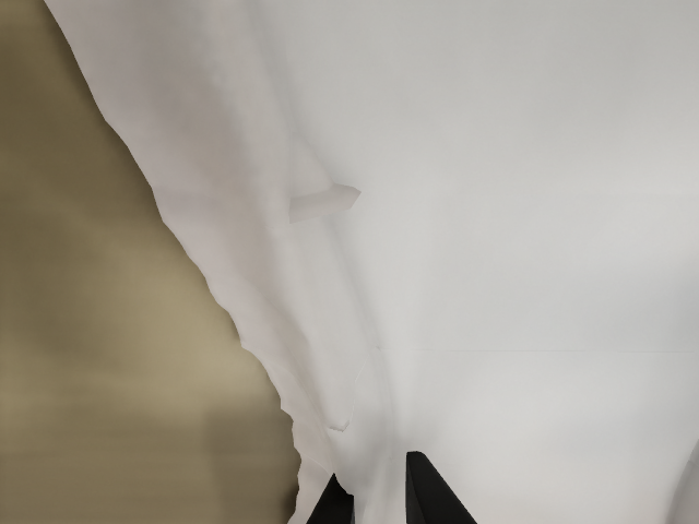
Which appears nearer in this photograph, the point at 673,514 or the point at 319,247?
the point at 319,247

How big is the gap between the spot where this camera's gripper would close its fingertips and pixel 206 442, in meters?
0.04

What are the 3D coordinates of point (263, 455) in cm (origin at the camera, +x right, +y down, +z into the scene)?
(-1.9, 4.2, 12.6)

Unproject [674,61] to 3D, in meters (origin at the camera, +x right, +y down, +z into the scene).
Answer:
(0.042, -0.026, 0.074)

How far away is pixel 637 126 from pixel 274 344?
0.06 meters

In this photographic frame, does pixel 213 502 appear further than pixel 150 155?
Yes

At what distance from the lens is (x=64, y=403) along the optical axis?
0.12 metres

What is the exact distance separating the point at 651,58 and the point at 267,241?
0.06 meters

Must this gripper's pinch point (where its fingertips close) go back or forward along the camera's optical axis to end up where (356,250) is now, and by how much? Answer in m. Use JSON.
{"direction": "back", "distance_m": 0.020}

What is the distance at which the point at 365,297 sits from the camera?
0.09 meters

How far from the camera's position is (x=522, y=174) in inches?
3.25

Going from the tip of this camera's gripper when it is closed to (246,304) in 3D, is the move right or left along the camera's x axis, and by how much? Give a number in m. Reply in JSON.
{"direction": "left", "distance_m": 0.023}

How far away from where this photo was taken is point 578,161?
82 millimetres

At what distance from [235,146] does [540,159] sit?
42 millimetres

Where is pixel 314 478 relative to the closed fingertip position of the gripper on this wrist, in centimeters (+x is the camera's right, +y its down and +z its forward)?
(-1.3, 0.2, 0.9)

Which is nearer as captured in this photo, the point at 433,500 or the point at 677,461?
the point at 433,500

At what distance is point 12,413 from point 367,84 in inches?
3.93

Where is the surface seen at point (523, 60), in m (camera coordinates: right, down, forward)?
(0.022, -0.026, 0.074)

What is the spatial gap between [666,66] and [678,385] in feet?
0.19

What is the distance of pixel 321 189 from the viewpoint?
8.2 cm

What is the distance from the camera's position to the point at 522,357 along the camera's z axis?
0.327ft

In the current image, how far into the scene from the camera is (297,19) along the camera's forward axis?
7.2 centimetres

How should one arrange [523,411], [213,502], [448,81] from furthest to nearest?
[213,502]
[523,411]
[448,81]

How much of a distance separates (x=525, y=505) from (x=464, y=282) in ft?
0.20

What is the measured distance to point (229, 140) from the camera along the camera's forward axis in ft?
0.23

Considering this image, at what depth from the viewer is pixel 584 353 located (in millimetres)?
99

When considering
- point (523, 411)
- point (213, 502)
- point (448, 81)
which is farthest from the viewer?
point (213, 502)
